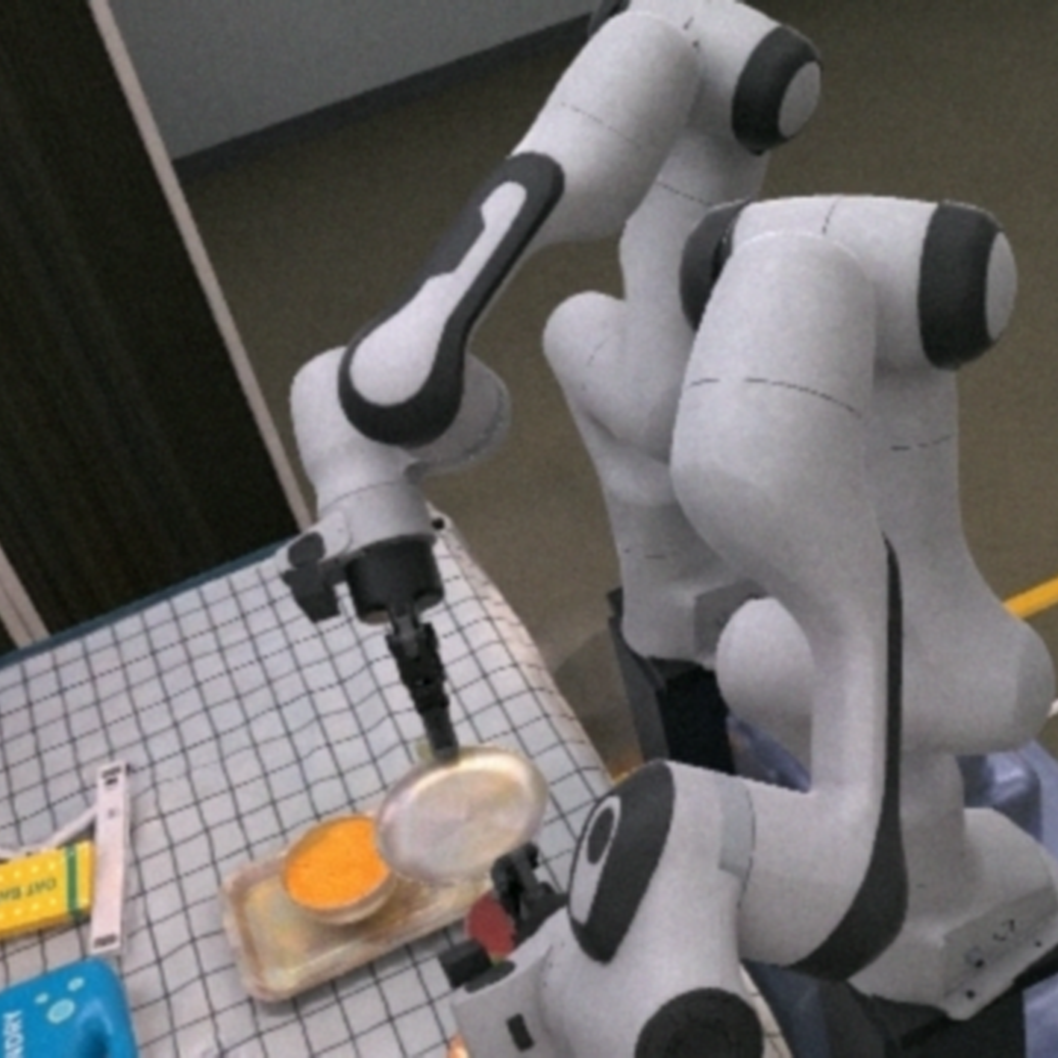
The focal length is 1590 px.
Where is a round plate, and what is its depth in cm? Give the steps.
Pixel: (471, 803)
Opposite edges: (388, 867), (531, 760)
Size in pixels = sqrt((531 - 388)^2 + (867 - 760)^2) = 179 px
True size ≈ 13.8 cm
Distance = focal length * true size / size in pixels = 1590 * 13.8 / 179 = 122.6 cm
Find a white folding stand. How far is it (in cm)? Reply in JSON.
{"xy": [113, 936], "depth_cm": 158.1}
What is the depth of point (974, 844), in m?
1.347
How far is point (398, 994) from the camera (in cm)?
148.5
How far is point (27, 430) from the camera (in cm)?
218.1
